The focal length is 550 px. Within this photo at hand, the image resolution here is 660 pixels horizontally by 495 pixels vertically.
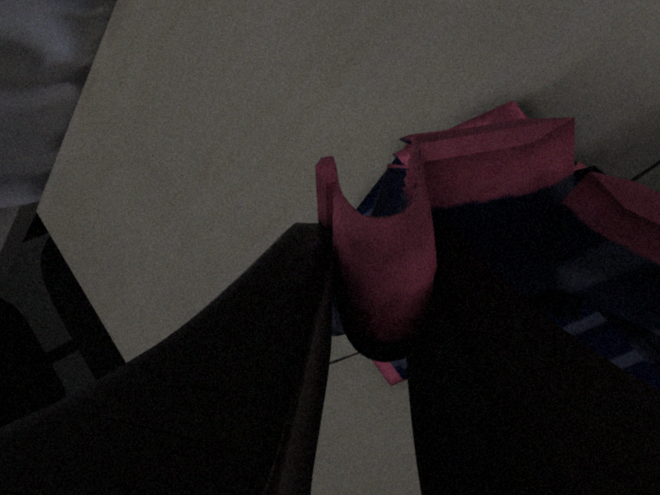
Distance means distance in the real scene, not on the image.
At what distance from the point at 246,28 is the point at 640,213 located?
0.375m

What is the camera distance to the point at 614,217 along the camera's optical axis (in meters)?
0.077

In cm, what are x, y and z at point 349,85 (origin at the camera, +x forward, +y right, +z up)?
(35.8, 1.2, 10.7)

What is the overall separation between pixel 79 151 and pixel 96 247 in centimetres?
12.1

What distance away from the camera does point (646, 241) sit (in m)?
0.080

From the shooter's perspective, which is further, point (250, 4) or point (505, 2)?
point (250, 4)

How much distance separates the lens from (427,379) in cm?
7.3

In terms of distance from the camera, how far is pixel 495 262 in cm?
10.6

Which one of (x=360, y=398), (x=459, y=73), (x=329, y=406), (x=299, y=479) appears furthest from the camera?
(x=329, y=406)

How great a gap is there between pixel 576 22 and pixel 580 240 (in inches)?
8.39

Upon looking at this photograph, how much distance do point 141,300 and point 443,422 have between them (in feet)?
2.071

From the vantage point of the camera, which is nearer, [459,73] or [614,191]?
[614,191]

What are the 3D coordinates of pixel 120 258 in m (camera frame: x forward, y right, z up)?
(0.649, -0.243, -0.012)

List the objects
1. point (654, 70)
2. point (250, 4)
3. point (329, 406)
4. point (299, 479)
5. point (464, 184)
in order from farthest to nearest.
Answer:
point (329, 406) > point (250, 4) > point (654, 70) > point (464, 184) > point (299, 479)

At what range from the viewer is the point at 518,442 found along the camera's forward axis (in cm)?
4.2

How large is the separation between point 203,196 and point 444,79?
0.266 metres

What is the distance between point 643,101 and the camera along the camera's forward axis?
10.05 inches

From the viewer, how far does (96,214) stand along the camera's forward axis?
64.9cm

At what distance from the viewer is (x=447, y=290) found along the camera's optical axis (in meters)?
0.068

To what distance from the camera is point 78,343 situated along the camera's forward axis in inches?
60.20

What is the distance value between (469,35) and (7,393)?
1481 millimetres

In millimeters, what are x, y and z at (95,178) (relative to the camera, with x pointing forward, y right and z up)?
(622, -263, 78)

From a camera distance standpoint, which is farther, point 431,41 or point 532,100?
point 431,41
